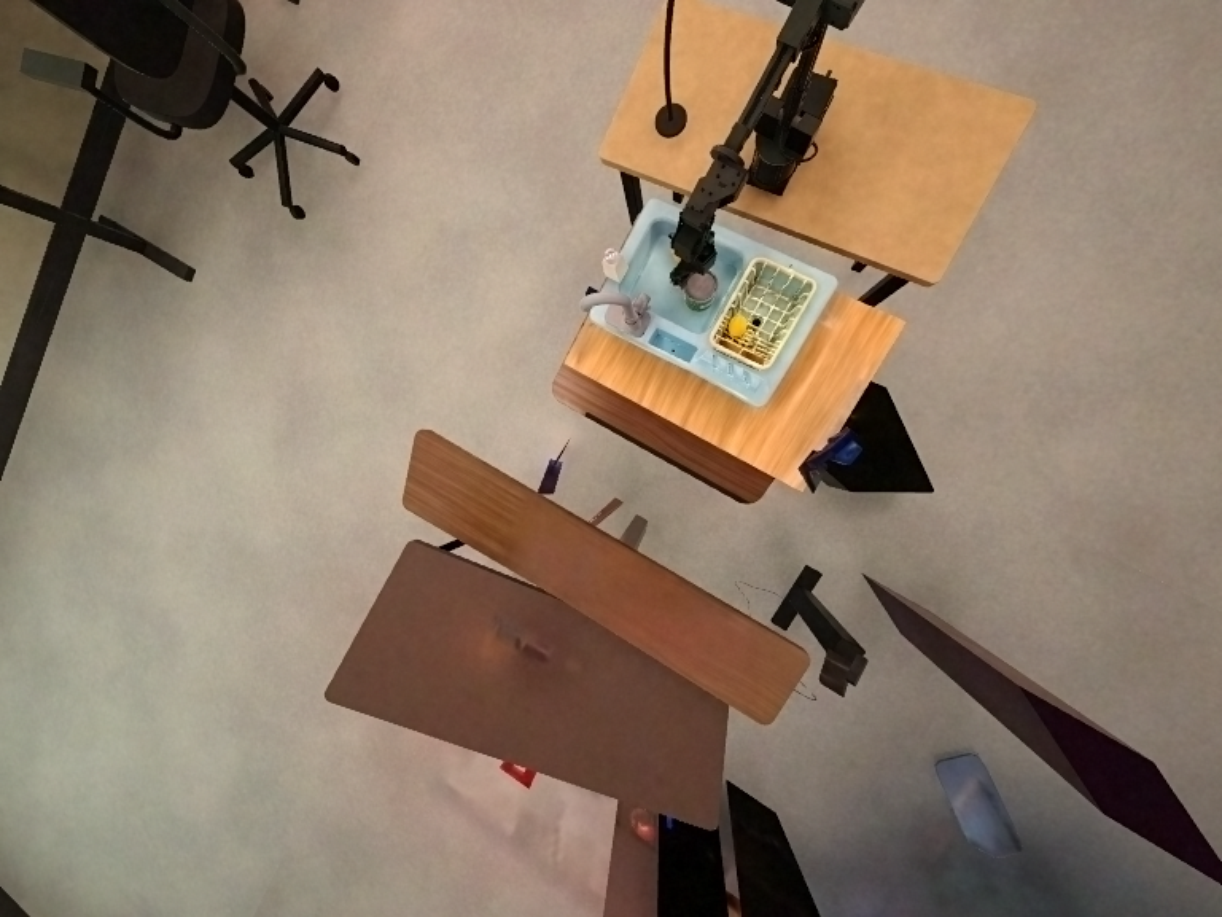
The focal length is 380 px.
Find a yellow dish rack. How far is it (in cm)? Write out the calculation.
Position in the image: (754, 358)
Opposite edges: (736, 359), (787, 268)
Span in the image = sqrt((787 - 736)^2 + (359 - 268)^2) = 104 px
Physical span ≈ 18.7 cm
Depth = focal length * physical span / span in the image = 380 * 18.7 / 104 = 68.3 cm
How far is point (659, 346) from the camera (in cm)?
79.2
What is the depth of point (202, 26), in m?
1.182
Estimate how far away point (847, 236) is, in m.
0.808
